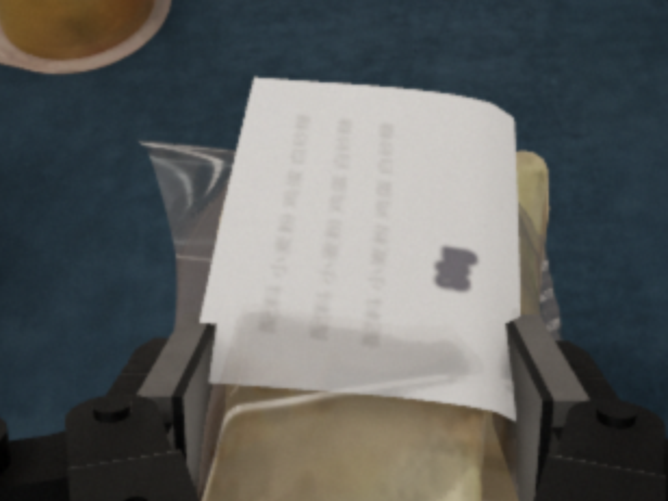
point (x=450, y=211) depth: 16.1 cm
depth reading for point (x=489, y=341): 14.3 cm
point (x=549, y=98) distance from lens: 38.3 cm
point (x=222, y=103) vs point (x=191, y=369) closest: point (x=191, y=369)
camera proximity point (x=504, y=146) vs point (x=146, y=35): point (x=504, y=146)
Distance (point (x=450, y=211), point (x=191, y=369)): 5.8 cm
